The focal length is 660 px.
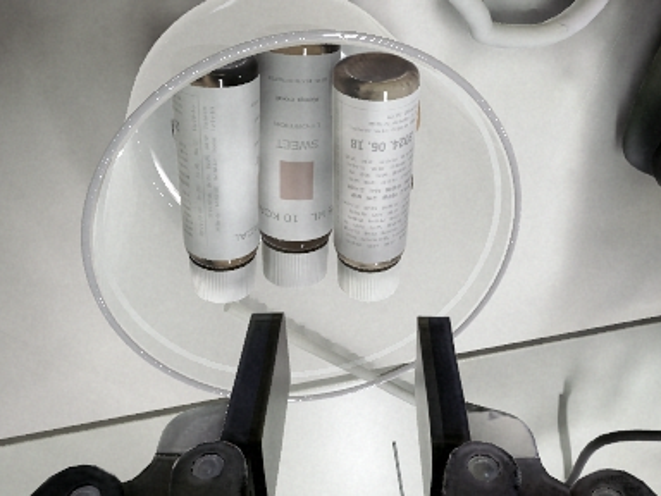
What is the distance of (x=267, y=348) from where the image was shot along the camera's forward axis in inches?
5.26

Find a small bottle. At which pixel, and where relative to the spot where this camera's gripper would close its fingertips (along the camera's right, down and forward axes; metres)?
(384, 136), offset (0.010, -0.052, 0.025)

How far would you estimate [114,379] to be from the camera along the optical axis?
0.29 metres

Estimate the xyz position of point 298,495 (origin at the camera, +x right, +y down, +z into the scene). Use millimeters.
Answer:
(-17, 136, 363)

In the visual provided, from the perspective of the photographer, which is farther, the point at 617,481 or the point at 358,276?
the point at 358,276

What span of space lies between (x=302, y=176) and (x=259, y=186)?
16 mm

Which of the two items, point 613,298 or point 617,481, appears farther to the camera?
point 613,298

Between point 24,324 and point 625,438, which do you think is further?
point 625,438

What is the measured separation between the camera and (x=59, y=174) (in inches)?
8.97

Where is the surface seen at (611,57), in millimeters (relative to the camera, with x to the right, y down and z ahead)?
(104, -71, 239)

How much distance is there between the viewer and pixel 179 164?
187mm

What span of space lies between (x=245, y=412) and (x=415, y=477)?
283 mm

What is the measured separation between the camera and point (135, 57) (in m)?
0.21

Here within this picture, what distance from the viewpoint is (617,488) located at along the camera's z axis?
10.0 centimetres

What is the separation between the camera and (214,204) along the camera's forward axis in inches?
7.44

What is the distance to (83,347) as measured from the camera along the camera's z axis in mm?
274

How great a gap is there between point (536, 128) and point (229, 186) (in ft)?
0.42

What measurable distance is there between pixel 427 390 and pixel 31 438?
0.795 feet
